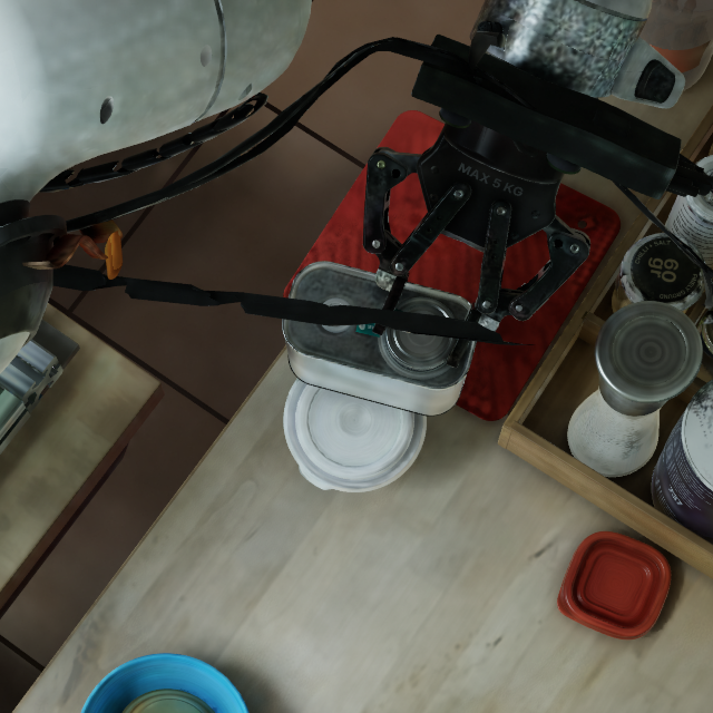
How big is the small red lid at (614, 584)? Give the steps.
Real size ≈ 6.8 cm
Opposite edges: (568, 566), (663, 604)
Apparent size = sqrt((663 - 568)^2 + (604 - 566)^2) = 102 px
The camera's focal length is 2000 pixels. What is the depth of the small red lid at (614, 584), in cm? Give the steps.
Distance = focal length * real size / apparent size = 2000 * 6.8 / 102 = 133.3 cm
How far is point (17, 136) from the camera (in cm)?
81.9
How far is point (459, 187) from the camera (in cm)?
114.5
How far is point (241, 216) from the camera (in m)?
2.423
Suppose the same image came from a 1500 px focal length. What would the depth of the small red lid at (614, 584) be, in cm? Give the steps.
Distance = focal length * real size / apparent size = 1500 * 6.8 / 102 = 100.0 cm
